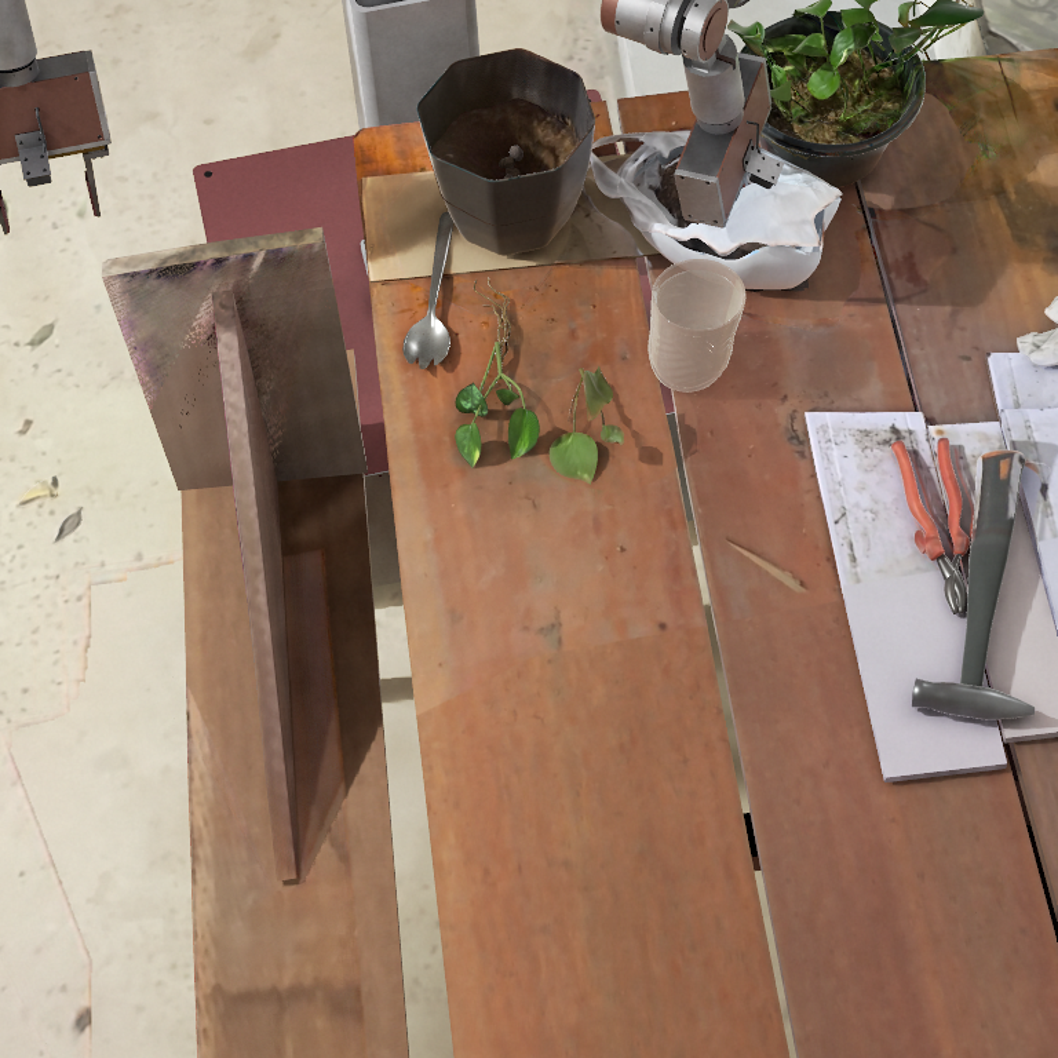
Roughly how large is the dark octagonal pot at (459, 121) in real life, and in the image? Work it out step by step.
Actual size ≈ 20.9 cm
Edges: (488, 53), (543, 247)
Size in pixels = sqrt((543 - 488)^2 + (247 - 53)^2) = 202 px
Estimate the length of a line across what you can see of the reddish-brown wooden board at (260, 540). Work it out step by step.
Actual size ≈ 62.7 cm
Edges: (233, 294), (298, 877)
Size in pixels = sqrt((298 - 233)^2 + (877 - 294)^2) = 587 px
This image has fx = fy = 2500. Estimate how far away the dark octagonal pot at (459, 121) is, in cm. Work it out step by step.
Distance = focal length * actual size / size in pixels = 2500 * 20.9 / 202 = 258.7 cm
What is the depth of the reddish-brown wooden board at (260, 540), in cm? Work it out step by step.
Distance = focal length * actual size / size in pixels = 2500 * 62.7 / 587 = 267.0 cm
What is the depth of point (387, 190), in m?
2.703
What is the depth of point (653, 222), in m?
2.592
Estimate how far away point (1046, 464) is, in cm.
244.5
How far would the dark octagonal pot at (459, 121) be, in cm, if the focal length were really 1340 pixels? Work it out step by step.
Distance = focal length * actual size / size in pixels = 1340 * 20.9 / 202 = 138.6 cm
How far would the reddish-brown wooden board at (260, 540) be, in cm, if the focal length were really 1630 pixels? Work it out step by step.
Distance = focal length * actual size / size in pixels = 1630 * 62.7 / 587 = 174.1 cm
